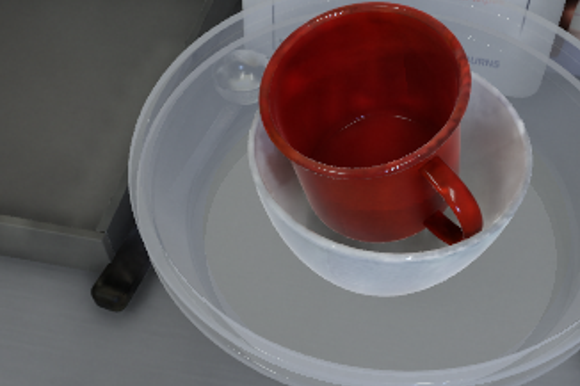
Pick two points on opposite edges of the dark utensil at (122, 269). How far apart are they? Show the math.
Actual span ≈ 1.9 cm
Endpoints: (112, 262), (142, 282)
Span in the image = √((142 − 112)² + (282 − 262)²) = 36 px
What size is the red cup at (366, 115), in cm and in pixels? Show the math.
Actual span ≈ 11.2 cm
Endpoints: (357, 3), (377, 243)
Span in the image = √((377 − 357)² + (243 − 3)²) = 241 px
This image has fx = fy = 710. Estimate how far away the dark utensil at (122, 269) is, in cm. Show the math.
Depth = focal length × actual span ÷ span in the image = 710 × 1.9 ÷ 36 = 37.5 cm
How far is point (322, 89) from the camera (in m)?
0.35
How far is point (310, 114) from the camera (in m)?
0.36
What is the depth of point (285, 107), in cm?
32.9
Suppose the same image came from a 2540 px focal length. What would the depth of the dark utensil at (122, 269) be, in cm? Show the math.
Depth = focal length × actual span ÷ span in the image = 2540 × 1.9 ÷ 36 = 134.1 cm
